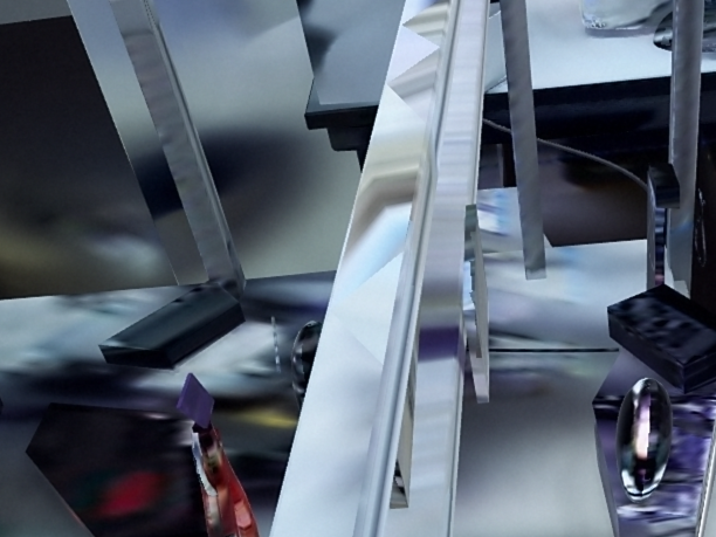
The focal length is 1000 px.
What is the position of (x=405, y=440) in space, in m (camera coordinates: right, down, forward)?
(0.025, 0.092, 0.532)

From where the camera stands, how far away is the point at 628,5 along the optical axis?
1.664 metres

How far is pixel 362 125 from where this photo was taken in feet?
5.639

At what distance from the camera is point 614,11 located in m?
1.673

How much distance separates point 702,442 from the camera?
3.380ft

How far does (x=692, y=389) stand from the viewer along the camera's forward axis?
1087mm

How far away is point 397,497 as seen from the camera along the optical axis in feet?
1.695

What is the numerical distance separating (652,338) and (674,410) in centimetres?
8.4

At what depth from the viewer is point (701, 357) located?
3.490ft

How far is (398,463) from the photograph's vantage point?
0.501m

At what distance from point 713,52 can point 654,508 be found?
2.921 ft

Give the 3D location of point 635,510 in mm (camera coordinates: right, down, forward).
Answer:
(280, 244, 979)

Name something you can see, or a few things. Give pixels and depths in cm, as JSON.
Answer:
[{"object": "shiny ellipsoid", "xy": [639, 468], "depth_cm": 96.1}, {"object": "black box", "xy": [686, 359], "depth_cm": 106.5}]
